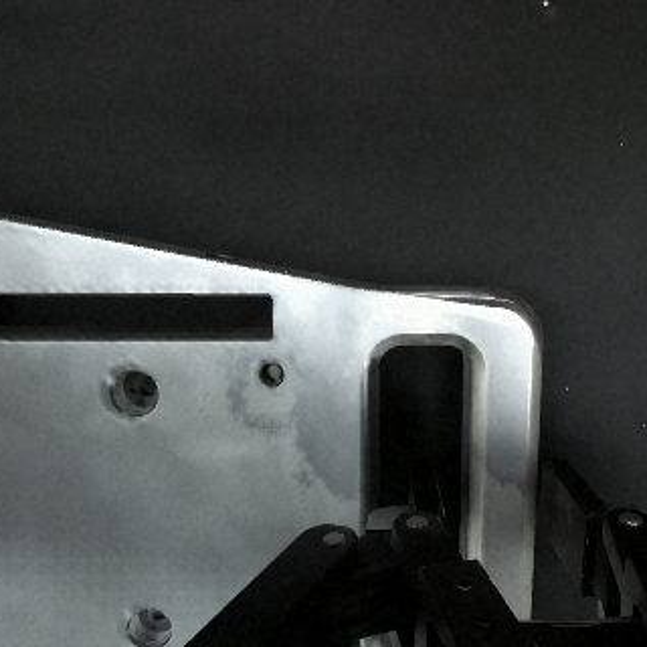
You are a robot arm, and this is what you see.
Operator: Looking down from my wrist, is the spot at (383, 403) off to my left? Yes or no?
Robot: Yes.
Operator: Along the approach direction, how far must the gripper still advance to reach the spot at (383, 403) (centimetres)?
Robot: 1.0 centimetres.
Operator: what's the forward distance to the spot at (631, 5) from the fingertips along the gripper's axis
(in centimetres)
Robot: 1.2 centimetres.
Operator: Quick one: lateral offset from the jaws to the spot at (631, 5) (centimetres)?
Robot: Right: 4.2 centimetres.
